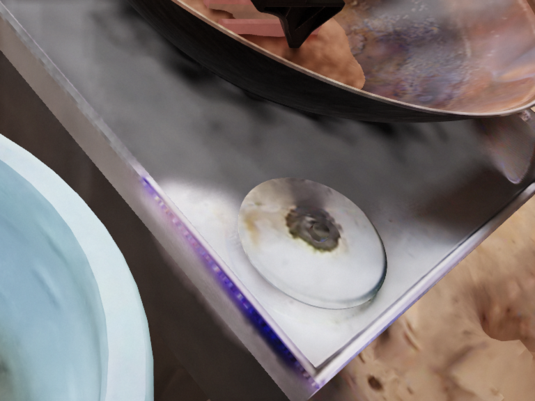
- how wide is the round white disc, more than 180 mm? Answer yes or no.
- No.
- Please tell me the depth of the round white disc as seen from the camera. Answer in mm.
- 396 mm.
